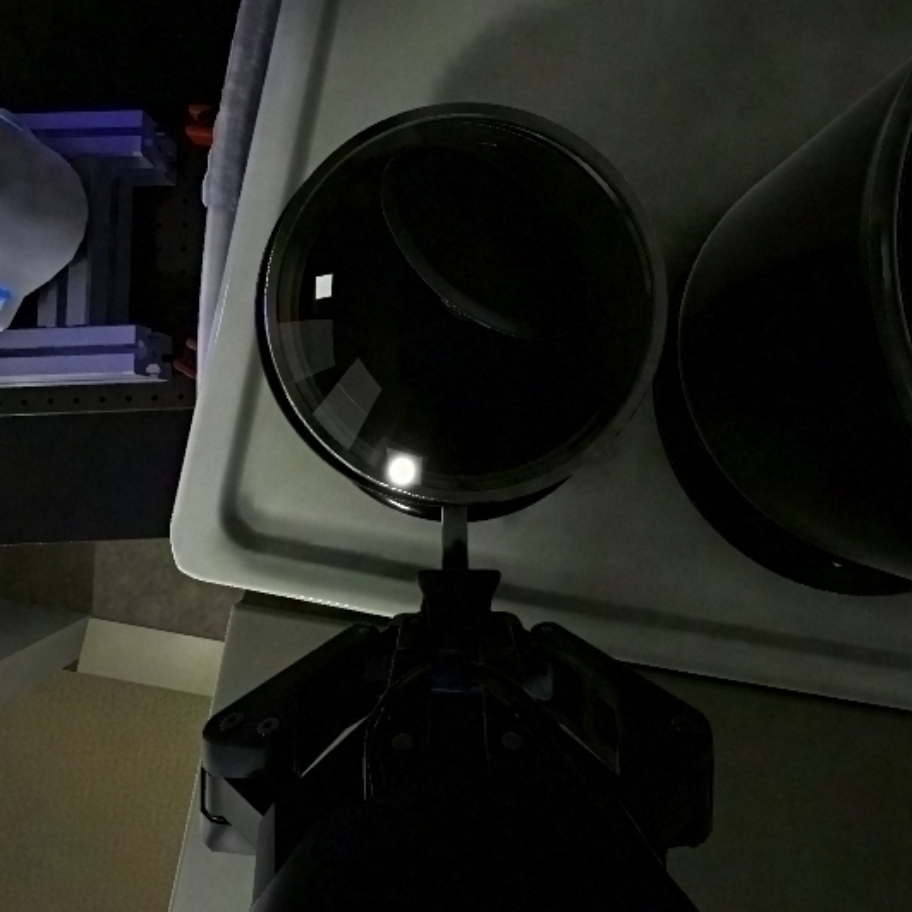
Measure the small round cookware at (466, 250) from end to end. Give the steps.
Actual span ≈ 15.0 cm
Opposite edges: (466, 101), (466, 504)
Span in the image = 504 - 101 = 403 px
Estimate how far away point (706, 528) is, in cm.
21.7
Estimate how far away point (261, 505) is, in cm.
21.7
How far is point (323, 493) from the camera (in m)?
0.218
